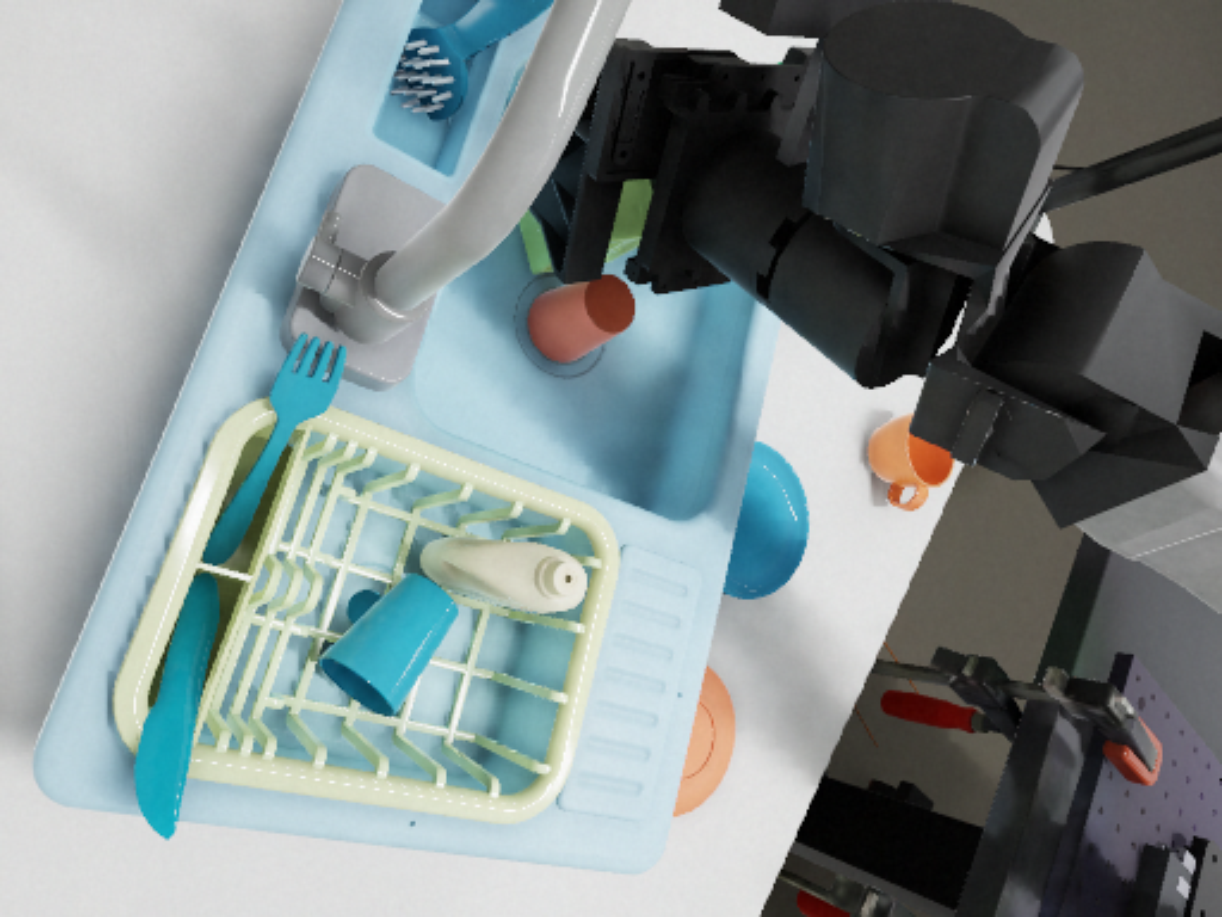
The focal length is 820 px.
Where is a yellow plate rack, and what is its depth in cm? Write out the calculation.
Location: (342, 784)
Opposite edges: (165, 555), (584, 715)
Size in pixels = √((584 - 165)² + (715 - 555)²) = 449 px
Actual size ≈ 18.2 cm
Depth = focal length · actual size / size in pixels = 820 · 18.2 / 449 = 33.2 cm
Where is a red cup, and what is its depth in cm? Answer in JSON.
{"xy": [562, 340], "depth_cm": 43.3}
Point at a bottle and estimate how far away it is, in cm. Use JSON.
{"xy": [445, 562], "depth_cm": 36.2}
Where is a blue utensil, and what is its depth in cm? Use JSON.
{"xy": [173, 712], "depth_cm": 28.3}
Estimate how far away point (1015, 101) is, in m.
0.215
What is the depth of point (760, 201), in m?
0.310
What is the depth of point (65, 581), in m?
0.354
